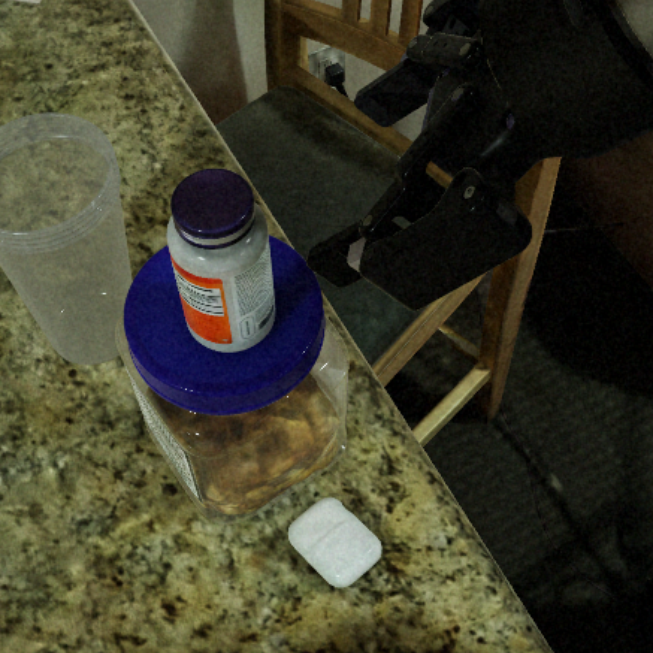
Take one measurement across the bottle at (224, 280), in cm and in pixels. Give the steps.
True span ~ 4.9 cm
Opposite edges: (178, 289), (271, 272)
Span in pixels = sqrt((271 - 178)**2 + (289 - 272)**2) = 95 px
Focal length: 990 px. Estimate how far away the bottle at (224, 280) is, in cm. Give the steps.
Distance = focal length * true span / span in pixels = 990 * 4.9 / 95 = 51.1 cm
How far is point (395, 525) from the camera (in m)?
0.636
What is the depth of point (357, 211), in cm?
121.5
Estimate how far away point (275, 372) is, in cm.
52.5
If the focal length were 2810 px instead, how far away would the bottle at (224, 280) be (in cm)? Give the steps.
Distance = focal length * true span / span in pixels = 2810 * 4.9 / 95 = 144.9 cm
